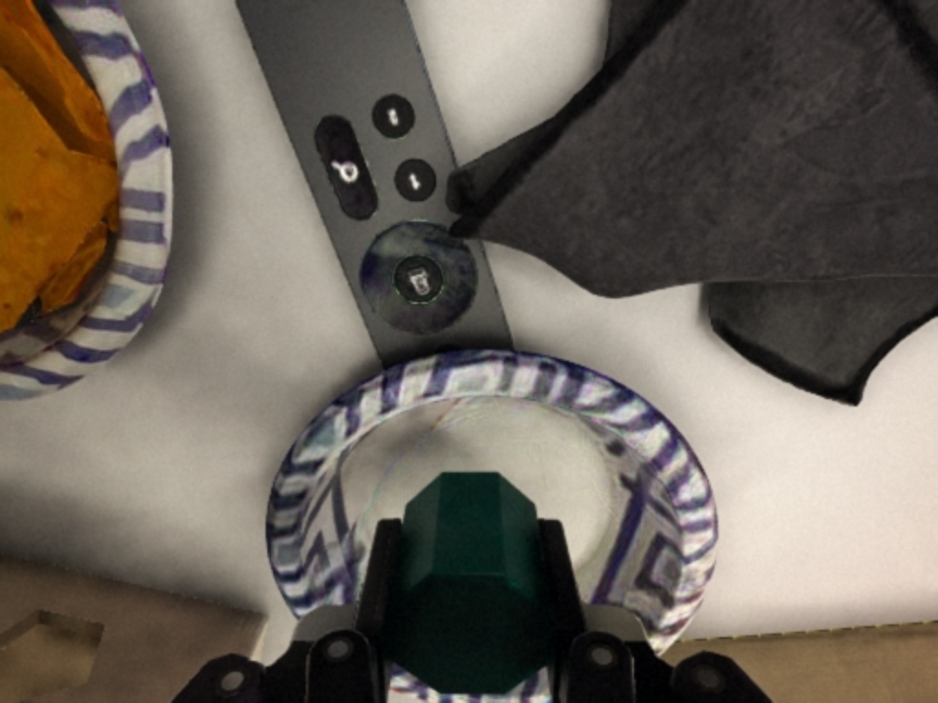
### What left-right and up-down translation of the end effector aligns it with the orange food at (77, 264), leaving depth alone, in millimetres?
117 to the left and 67 up

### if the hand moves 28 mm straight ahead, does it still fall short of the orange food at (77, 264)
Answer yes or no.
Yes.

